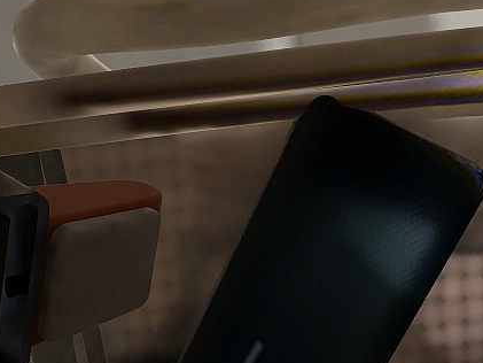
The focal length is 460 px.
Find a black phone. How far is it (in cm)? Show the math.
Position in the image: (386, 240)
Edge pixels: (238, 235), (413, 319)
Span in pixels = √((413 - 238)² + (319 - 235)²) = 194 px
Actual span ≈ 6.5 cm
Depth = focal length · actual span / span in pixels = 460 · 6.5 / 194 = 15.4 cm
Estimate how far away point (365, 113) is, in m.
0.141
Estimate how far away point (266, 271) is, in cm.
15.1
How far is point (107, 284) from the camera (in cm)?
9.2
